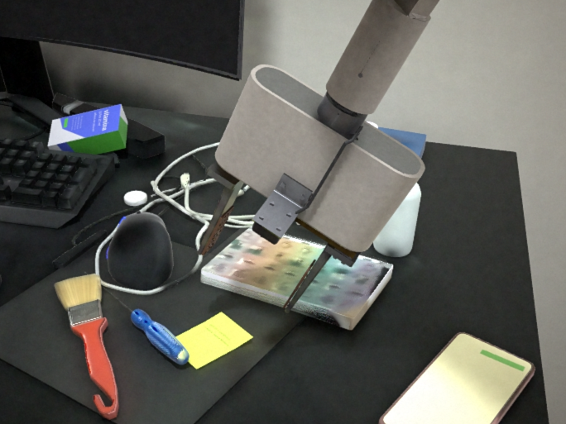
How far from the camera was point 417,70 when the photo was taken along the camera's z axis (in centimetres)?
113.9

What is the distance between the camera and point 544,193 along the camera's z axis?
3.898ft

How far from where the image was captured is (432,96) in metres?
1.15

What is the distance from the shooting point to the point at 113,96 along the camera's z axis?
1.28m

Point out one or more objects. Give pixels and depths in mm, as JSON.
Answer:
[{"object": "small box", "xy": [103, 121], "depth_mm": 999}, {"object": "paint brush", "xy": [92, 323], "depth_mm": 697}, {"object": "black mouse", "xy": [128, 263], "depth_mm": 756}, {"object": "smartphone", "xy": [434, 421], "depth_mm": 619}, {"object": "blue screwdriver", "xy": [175, 353], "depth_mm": 657}, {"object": "white cable", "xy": [159, 193], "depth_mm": 915}]

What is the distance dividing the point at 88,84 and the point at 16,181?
1.319 feet

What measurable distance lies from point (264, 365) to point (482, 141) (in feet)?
2.09

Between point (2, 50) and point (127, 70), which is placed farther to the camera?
point (127, 70)

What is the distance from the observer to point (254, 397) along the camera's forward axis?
0.64 meters

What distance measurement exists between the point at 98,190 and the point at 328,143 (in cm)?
46.3

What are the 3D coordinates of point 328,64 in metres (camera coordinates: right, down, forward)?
(0.070, -0.226, 1.165)

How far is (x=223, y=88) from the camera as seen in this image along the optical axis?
4.016ft

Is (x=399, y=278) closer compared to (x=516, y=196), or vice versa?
(x=399, y=278)

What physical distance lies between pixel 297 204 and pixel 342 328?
18.6 centimetres

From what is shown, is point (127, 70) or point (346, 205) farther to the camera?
point (127, 70)

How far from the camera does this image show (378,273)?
2.583 ft

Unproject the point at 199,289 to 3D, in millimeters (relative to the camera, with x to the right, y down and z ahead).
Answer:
(-86, 80, 769)

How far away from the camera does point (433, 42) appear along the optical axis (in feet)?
3.65
